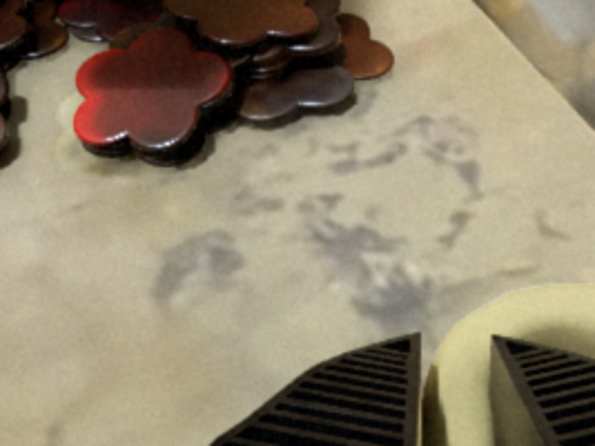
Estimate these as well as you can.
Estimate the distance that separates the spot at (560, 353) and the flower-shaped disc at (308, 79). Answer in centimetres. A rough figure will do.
14 centimetres
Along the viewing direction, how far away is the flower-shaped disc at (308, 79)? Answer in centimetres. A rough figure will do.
24 centimetres
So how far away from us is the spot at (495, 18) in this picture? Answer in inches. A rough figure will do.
48 inches
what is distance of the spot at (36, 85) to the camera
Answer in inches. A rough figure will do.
10 inches
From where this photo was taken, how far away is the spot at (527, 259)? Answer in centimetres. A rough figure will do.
19 centimetres
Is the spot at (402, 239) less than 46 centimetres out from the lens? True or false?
true
